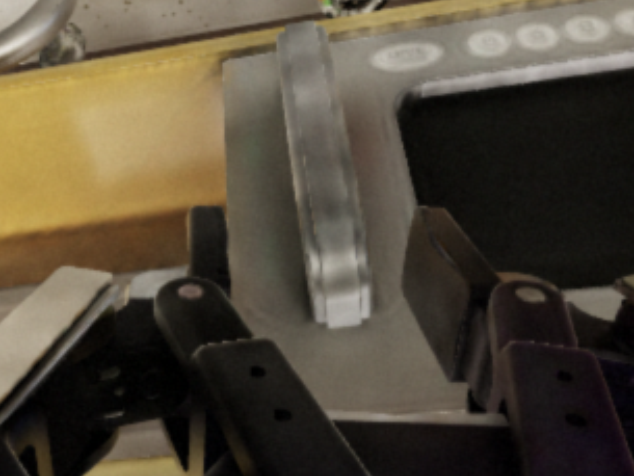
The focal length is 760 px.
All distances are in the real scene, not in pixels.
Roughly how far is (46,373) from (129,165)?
252 mm

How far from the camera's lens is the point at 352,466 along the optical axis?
0.085 metres

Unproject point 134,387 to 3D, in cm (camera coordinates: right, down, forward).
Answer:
(-3.0, 2.4, 12.0)

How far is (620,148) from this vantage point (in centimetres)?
26.5

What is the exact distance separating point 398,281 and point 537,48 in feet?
0.370

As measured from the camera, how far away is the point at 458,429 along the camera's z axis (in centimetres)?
10.4

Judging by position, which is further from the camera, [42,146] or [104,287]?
[42,146]

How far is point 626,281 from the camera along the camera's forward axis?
0.439ft

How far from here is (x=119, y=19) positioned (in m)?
0.559

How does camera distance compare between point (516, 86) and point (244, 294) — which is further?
point (516, 86)

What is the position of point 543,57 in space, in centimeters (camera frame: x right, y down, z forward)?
(7.6, -6.2, 28.4)

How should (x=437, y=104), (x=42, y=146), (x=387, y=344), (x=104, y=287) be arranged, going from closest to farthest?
(x=104, y=287) < (x=387, y=344) < (x=437, y=104) < (x=42, y=146)

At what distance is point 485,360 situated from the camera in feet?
0.457

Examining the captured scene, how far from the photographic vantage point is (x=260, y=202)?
0.249 metres

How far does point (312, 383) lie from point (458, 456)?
0.356 feet

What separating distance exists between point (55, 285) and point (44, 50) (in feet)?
1.383

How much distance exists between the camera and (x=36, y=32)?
1.154ft

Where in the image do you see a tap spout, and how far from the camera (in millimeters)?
(42, 17), 353 millimeters
